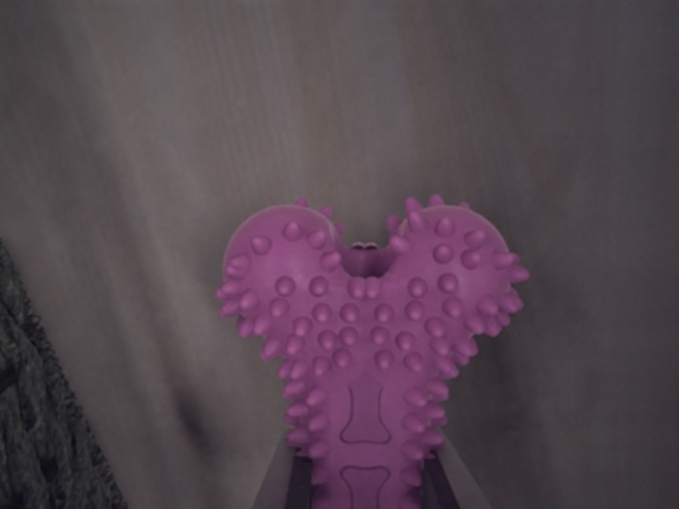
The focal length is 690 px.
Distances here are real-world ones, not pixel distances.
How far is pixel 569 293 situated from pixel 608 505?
2.98 inches

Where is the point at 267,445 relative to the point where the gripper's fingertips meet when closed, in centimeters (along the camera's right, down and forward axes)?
(-2.9, 1.4, 6.1)

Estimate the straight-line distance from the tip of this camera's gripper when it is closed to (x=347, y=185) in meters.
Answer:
0.075

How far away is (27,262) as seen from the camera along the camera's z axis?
0.678 feet

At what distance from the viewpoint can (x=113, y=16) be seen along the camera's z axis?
0.184 metres

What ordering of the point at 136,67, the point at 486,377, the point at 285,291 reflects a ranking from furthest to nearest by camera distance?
the point at 486,377 → the point at 136,67 → the point at 285,291

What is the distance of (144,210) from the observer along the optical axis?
0.658 feet

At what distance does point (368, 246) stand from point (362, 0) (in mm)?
70

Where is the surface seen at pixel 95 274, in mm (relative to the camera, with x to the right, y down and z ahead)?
(-73, 6, 207)

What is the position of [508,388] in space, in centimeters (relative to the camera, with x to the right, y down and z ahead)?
(5.2, 4.1, 21.3)

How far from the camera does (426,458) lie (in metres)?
0.143

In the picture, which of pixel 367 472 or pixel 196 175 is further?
pixel 196 175

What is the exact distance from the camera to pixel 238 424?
221 mm

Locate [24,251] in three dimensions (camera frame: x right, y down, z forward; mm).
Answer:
(-94, -1, 206)

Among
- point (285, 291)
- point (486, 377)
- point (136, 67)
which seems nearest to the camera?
point (285, 291)

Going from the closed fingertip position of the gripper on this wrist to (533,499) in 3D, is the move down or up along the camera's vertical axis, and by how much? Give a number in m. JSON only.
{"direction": "down", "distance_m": 0.033}

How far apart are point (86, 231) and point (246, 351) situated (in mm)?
59

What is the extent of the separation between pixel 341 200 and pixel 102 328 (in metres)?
0.084

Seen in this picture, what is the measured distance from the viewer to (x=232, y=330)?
0.692ft

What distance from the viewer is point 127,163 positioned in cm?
19.6

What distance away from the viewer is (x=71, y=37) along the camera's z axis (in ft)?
0.612

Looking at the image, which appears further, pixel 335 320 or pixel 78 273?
pixel 78 273

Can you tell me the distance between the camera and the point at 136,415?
22.1 cm

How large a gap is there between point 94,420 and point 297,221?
133 mm

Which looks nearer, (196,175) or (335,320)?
(335,320)

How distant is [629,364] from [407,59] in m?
0.113

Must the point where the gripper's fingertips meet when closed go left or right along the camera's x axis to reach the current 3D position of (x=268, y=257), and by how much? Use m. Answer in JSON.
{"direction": "left", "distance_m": 0.019}
